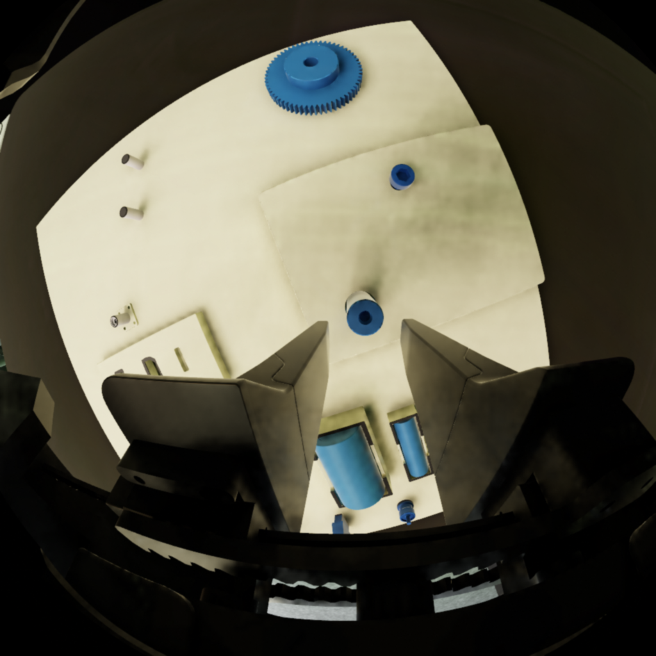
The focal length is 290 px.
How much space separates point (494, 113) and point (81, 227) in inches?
13.16

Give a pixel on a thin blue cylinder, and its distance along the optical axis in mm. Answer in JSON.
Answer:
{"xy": [419, 462], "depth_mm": 174}

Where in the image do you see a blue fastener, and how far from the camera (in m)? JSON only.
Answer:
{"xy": [401, 176], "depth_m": 0.131}

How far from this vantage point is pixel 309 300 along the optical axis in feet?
0.516

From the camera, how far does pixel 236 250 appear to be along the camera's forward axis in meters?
0.167

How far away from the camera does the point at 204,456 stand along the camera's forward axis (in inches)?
1.63

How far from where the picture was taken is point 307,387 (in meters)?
0.071

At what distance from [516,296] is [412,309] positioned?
0.078 m

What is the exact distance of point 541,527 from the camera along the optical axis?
0.023 metres

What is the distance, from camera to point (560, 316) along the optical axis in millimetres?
168

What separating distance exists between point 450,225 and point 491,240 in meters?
0.027

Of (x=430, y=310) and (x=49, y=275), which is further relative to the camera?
(x=49, y=275)

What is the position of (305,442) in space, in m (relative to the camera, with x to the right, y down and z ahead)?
(-0.006, 0.030, 0.071)

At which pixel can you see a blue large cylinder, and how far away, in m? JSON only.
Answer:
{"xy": [350, 459], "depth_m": 0.156}

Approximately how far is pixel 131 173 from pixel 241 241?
11.3 centimetres

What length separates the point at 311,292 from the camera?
0.513 ft

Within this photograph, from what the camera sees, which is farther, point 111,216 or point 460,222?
point 111,216

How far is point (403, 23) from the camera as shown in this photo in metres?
0.123

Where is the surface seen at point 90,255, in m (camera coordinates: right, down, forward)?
(-0.194, -0.059, 0.174)

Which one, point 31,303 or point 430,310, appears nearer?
point 430,310

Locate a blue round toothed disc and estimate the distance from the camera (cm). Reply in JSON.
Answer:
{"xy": [328, 75], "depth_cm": 12.3}
